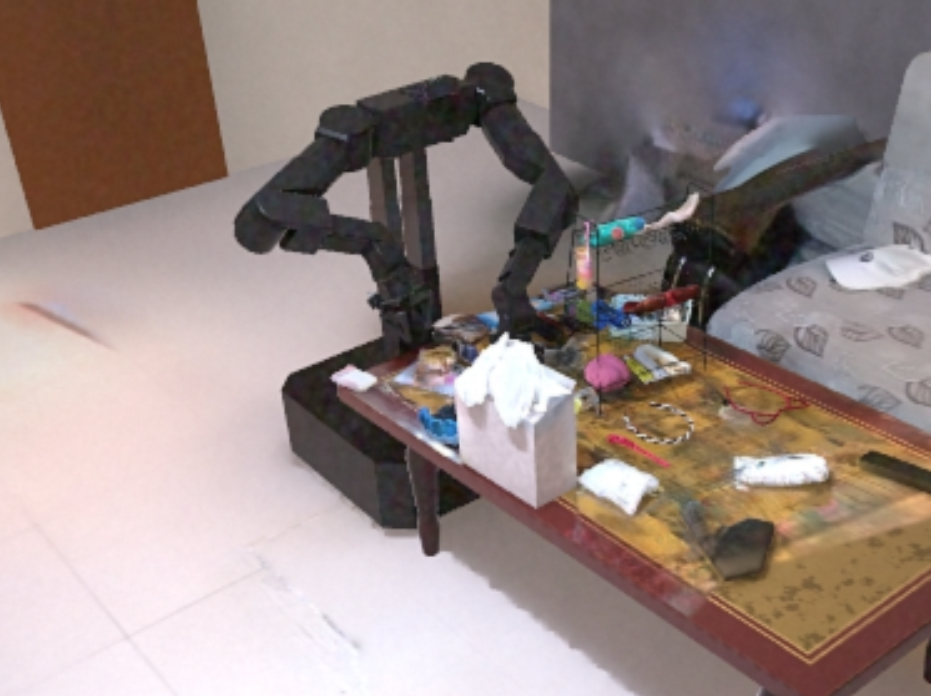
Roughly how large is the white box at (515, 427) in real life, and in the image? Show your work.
Real size ≈ 31.6 cm
Opposite edges: (515, 339), (515, 496)
Size in pixels = 496 - 339 = 157 px
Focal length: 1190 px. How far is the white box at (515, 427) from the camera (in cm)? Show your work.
Depth = focal length * real size / size in pixels = 1190 * 31.6 / 157 = 239.5 cm
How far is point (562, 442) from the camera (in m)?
2.33
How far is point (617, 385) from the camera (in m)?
2.66
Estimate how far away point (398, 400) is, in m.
2.74
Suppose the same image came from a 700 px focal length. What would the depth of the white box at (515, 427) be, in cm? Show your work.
Depth = focal length * real size / size in pixels = 700 * 31.6 / 157 = 140.9 cm
